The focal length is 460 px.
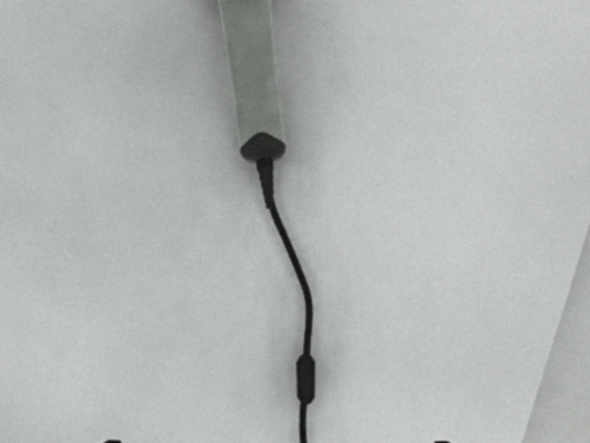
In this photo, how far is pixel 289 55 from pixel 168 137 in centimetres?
10.2

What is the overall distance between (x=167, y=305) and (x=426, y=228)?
0.633 ft

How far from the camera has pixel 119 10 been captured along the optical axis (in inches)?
12.54

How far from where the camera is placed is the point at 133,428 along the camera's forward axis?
1.058ft

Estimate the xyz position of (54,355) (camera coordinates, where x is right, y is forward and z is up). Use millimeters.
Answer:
(-173, 320, -96)

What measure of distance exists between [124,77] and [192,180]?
8.6 centimetres

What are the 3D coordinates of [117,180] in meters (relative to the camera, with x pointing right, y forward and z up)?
(-0.126, 0.320, 0.029)

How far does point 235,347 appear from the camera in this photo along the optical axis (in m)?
0.324

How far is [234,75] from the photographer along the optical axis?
0.885 ft

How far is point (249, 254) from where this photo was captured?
0.323m

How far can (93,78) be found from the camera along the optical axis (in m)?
0.318

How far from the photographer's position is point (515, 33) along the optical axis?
32.7 centimetres

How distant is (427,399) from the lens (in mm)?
329

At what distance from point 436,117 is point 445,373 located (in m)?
0.183
